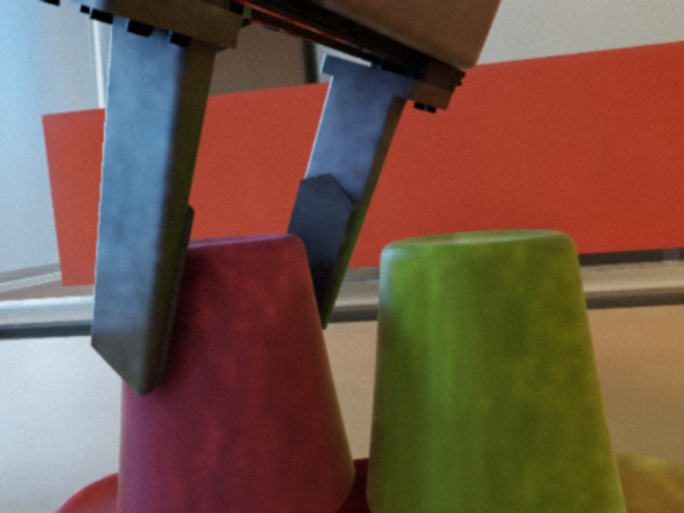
### I want to know how far the spot at <574, 458> is from the camera. Give it in m.
about 0.123 m

### I want to know how far the spot at <489, 499> is from the camera. Give it in m.
about 0.121 m

### I want to know how far the spot at <407, 364> is from the camera. Give it in m.
about 0.133 m

### I want to know how far the spot at <354, 216> is from the camera. Give it in m.
about 0.165 m

### I want to know how far the spot at <136, 499> is from the camera. Give it in m.
about 0.134 m

### I want to know how far the spot at <479, 368> is from the camera. Give it in m.
about 0.122 m

### Where along the depth axis is the spot at <170, 430>, counting from the camera (m)?
about 0.129 m

